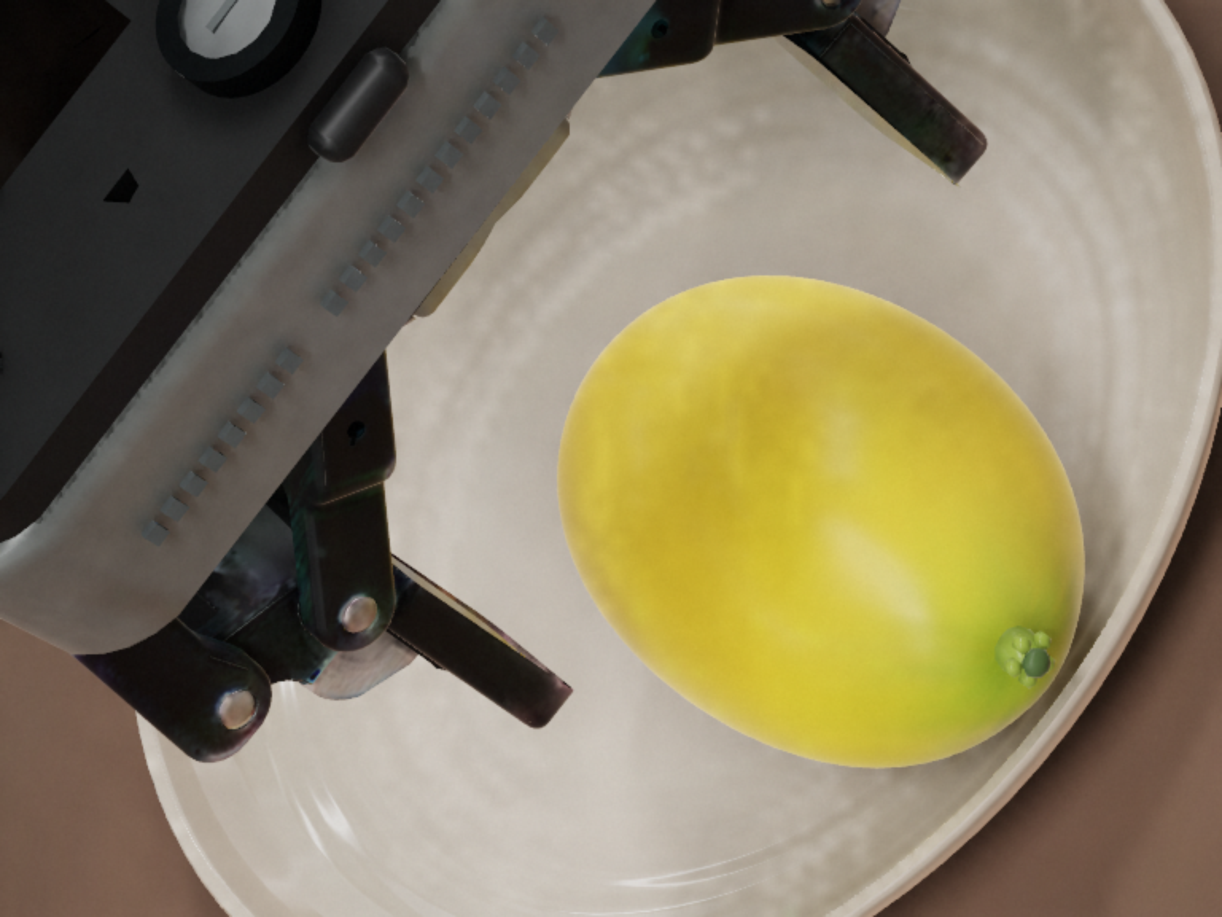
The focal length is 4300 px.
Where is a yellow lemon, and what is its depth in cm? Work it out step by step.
Position in the image: (930, 527)
Edge pixels: (699, 708), (948, 334)
Span in the image = √((948 − 699)² + (708 − 334)²) = 449 px
Physical span ≈ 6.2 cm
Depth = focal length × physical span / span in the image = 4300 × 6.2 / 449 = 59.4 cm
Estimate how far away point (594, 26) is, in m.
0.419
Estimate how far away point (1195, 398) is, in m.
0.611
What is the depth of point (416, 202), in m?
0.413
